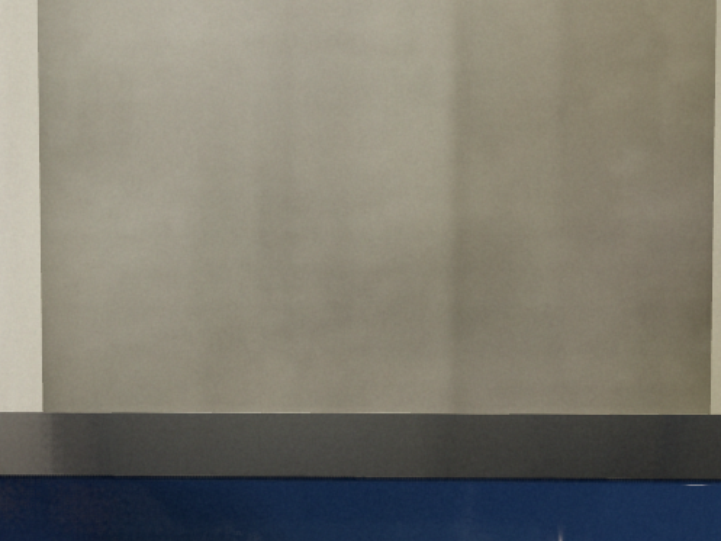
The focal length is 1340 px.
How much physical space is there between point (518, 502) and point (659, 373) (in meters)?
0.47

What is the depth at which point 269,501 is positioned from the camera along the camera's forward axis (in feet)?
0.55

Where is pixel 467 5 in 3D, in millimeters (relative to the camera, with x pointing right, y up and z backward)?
(49, 121, -614)

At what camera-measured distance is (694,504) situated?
0.17 metres

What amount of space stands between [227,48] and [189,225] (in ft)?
0.27

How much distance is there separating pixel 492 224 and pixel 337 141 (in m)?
0.08

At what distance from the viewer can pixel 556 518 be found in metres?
0.17

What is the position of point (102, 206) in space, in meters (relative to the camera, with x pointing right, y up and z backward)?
(-0.120, 0.030, -0.621)

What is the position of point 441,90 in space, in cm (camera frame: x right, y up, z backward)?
(3.7, 8.2, -61.6)

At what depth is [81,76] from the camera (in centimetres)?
61.8

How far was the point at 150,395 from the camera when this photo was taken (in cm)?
62.6

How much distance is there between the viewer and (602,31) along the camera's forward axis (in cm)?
61.4

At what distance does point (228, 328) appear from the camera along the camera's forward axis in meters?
0.62

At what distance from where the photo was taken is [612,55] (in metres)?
0.61

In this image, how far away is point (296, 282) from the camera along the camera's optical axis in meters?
0.62

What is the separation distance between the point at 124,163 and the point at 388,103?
0.411ft
